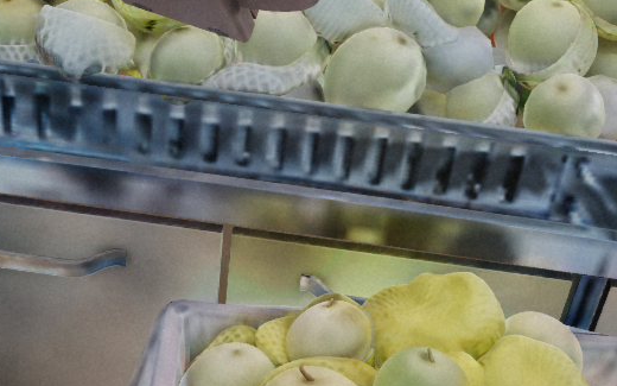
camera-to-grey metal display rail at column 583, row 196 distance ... 39.5 inches
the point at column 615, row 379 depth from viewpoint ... 40.2 inches
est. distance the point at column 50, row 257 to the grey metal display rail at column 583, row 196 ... 22.3 inches
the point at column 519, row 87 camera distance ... 40.5 inches
